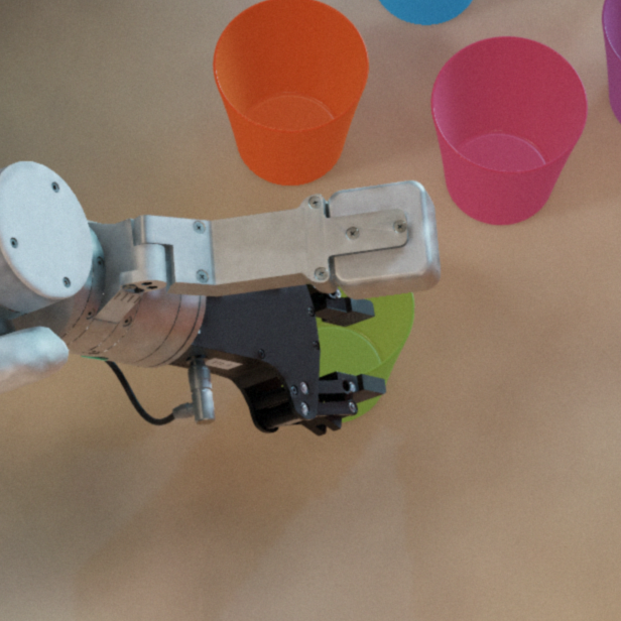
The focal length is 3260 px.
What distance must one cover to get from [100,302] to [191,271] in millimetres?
40

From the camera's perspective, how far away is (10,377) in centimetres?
129.4

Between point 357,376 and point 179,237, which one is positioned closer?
point 179,237

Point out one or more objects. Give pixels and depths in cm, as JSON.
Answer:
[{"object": "magenta plastic cup", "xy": [488, 159], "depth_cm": 169.7}, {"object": "orange plastic cup", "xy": [291, 99], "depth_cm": 171.1}]

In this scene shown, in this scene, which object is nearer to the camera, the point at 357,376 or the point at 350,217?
the point at 350,217

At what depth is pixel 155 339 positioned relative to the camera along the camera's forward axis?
1.393m

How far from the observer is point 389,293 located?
136.5 cm

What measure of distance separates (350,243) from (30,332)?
5.55 inches

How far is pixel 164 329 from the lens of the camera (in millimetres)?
1393

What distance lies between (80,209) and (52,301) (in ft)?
0.149

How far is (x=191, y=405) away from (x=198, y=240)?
0.331 feet

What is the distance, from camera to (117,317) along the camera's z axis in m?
1.367

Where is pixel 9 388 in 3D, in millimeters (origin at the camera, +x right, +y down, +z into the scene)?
(-122, 32, 1316)

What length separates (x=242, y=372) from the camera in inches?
57.78

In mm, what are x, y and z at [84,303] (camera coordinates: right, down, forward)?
(-94, -3, 1351)

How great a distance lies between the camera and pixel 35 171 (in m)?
1.315

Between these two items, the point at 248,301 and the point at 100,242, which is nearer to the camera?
the point at 100,242

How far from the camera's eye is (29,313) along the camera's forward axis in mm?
1355
